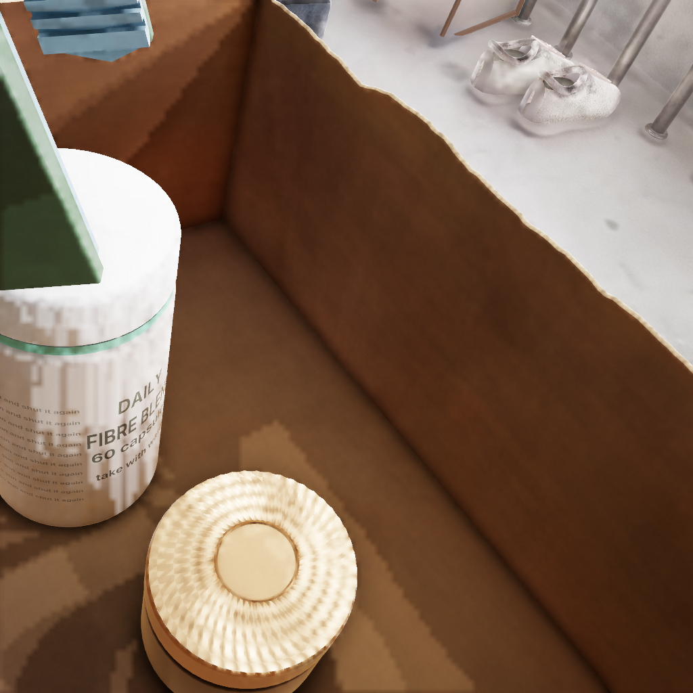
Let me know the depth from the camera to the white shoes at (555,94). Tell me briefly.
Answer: Close to 53.2 in.
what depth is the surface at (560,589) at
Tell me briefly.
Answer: Close to 9.2 in.
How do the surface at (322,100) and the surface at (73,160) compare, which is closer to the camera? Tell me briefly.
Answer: The surface at (73,160) is in front.
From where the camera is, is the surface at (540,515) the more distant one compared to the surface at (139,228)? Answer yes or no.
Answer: yes
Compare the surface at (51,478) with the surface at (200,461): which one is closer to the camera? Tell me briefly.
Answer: The surface at (51,478) is nearer the lens.
